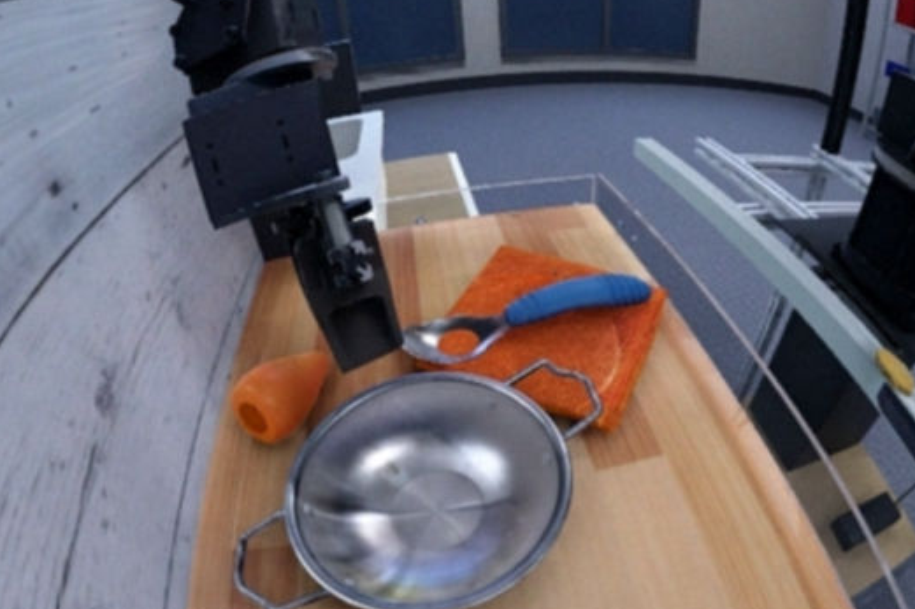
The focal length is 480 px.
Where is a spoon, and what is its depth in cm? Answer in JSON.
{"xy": [534, 304], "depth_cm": 22.7}
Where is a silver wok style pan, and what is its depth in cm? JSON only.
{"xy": [369, 506], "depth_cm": 17.5}
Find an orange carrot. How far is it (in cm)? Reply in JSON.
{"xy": [264, 413], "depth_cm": 18.2}
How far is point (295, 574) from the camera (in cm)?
15.7
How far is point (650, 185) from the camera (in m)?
1.74
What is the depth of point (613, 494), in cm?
17.6
